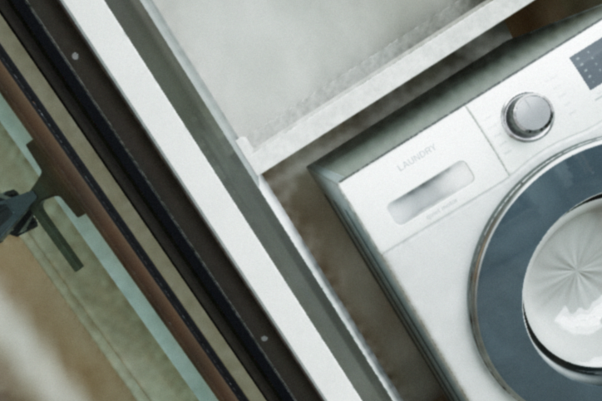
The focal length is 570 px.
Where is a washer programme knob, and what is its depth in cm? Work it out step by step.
Pixel: (536, 114)
Opposite edges: (514, 99), (545, 130)
Size in the image = √((545 - 514)² + (130 - 99)²) = 44 px
Real size ≈ 6.5 cm
Depth = focal length · real size / size in the image = 570 · 6.5 / 44 = 84.2 cm
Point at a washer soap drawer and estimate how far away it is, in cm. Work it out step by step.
Pixel: (403, 199)
Opposite edges: (357, 219), (487, 141)
Size in the image = √((487 - 357)² + (219 - 141)²) = 152 px
Real size ≈ 23.3 cm
Depth = focal length · real size / size in the image = 570 · 23.3 / 152 = 87.4 cm
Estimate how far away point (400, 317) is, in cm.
151.7
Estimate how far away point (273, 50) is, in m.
1.548
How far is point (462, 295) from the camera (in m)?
0.924
